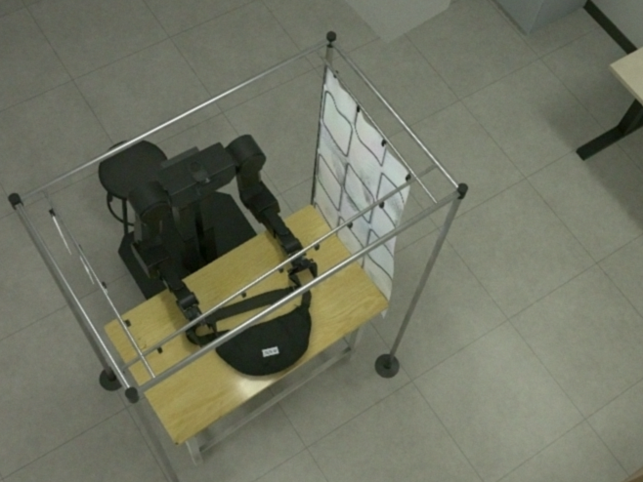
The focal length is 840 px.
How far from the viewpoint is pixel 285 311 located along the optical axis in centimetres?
332.5

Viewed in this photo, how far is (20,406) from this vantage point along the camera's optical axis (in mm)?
3832

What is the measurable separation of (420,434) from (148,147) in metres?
1.85

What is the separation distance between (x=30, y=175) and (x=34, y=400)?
1.21m

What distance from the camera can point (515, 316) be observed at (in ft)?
13.72

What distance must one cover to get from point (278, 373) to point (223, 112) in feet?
6.22

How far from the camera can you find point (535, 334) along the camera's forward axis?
4146mm

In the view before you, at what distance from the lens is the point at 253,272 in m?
3.39

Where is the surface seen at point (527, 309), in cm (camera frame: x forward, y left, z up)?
(420.2, -103.9, -34.8)

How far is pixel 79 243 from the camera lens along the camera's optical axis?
165.91 inches

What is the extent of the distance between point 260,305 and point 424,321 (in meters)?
1.12

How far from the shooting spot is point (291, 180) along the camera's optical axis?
175.39 inches

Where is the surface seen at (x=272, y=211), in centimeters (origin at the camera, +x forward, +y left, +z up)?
(335.7, 19.7, 11.9)

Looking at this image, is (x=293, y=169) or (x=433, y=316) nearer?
(x=433, y=316)

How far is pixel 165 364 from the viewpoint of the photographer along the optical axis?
3.20 metres

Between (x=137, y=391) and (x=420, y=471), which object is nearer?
(x=137, y=391)

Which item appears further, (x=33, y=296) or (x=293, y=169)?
(x=293, y=169)
